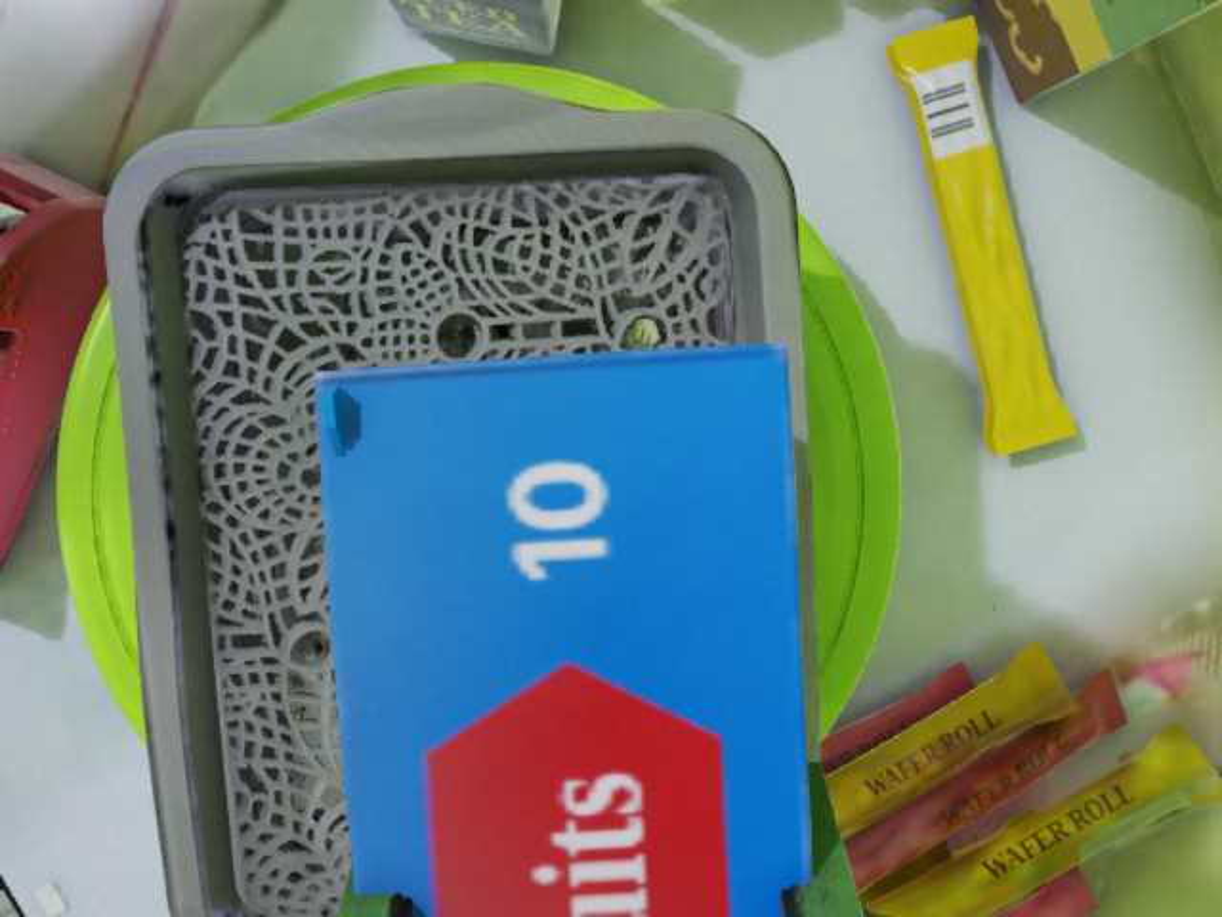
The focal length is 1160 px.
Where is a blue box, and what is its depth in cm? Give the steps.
Position in the image: (650, 497)
Edges: (332, 657), (801, 627)
Apparent size = √((801 − 332)² + (657 − 627)²) = 470 px
True size ≈ 5.1 cm
Distance from the camera = focal length × true size ÷ apparent size = 1160 × 5.1 ÷ 470 = 12.6 cm
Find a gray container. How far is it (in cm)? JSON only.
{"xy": [768, 300], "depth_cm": 31.1}
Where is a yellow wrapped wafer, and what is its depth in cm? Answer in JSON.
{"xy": [1106, 797], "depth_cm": 46.8}
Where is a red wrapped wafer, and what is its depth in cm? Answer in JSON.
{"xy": [1003, 765], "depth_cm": 47.6}
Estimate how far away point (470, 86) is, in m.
0.304
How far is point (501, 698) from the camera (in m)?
0.126
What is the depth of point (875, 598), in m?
0.430
